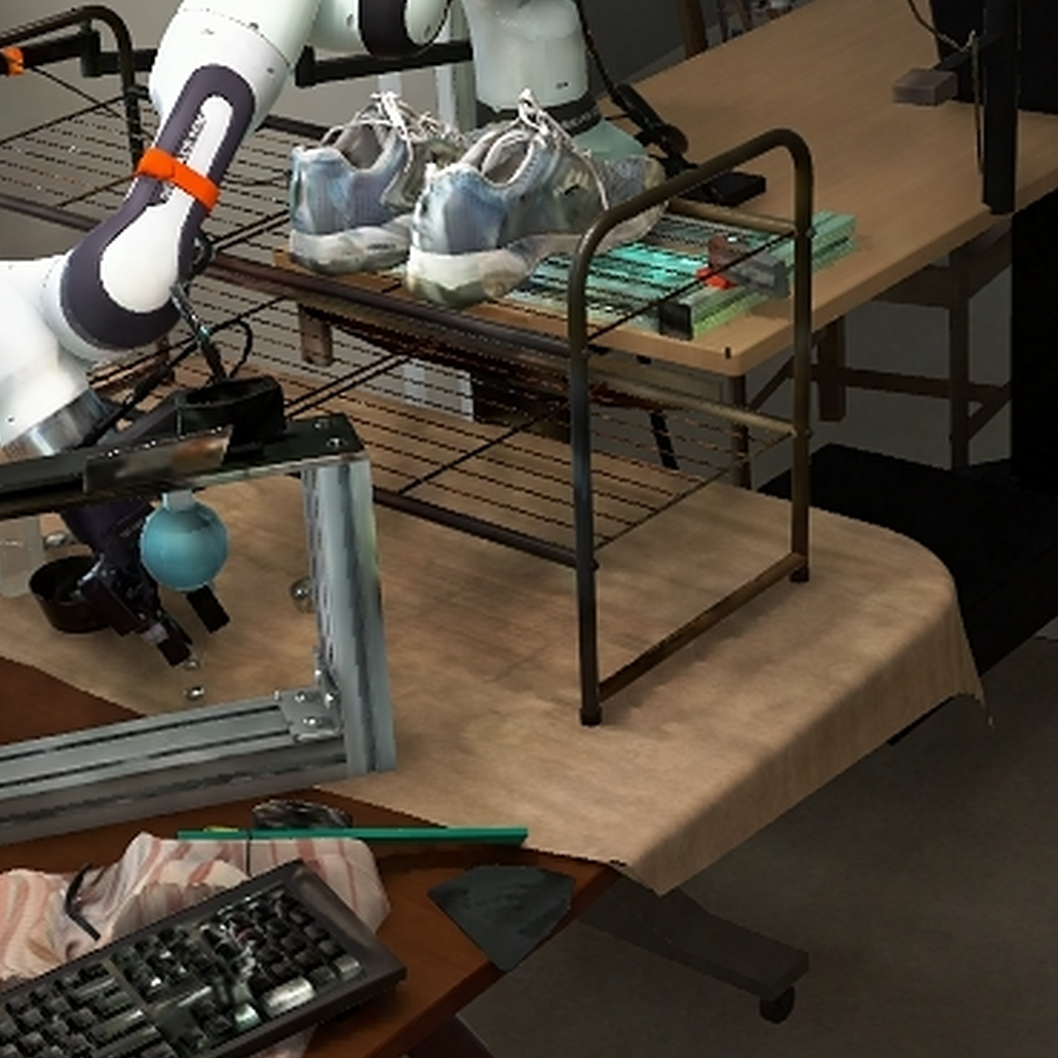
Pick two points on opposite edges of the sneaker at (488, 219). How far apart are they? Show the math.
Physical size ~ 18.1 cm
Edges: (404, 284), (580, 149)
Apparent size = sqrt((580 - 404)**2 + (284 - 149)**2) = 222 px
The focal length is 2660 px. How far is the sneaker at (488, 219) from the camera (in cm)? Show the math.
Depth = focal length * physical size / apparent size = 2660 * 18.1 / 222 = 216.9 cm
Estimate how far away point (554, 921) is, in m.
1.83
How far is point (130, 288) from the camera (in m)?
2.07
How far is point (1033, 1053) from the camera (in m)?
2.84
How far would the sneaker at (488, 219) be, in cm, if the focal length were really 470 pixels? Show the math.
Depth = focal length * physical size / apparent size = 470 * 18.1 / 222 = 38.3 cm
